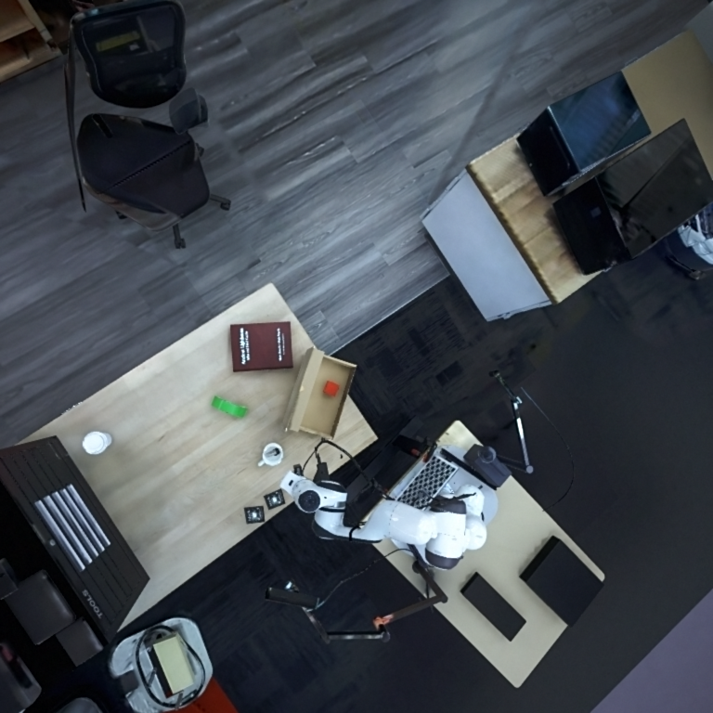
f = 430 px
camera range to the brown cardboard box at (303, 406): 1.54 metres.
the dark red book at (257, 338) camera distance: 1.77 metres.
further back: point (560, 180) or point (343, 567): Point (343, 567).
